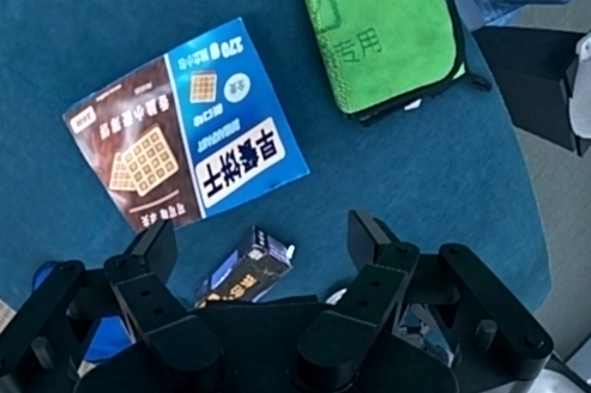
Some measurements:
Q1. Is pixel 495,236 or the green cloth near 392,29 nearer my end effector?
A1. green cloth near 392,29

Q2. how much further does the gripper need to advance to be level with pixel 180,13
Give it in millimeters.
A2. 140

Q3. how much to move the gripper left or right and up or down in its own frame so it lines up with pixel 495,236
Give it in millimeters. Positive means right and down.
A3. 349, 134

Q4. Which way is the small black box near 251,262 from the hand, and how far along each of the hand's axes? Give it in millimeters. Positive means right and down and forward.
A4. -8, 104, 141

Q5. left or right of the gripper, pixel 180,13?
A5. left

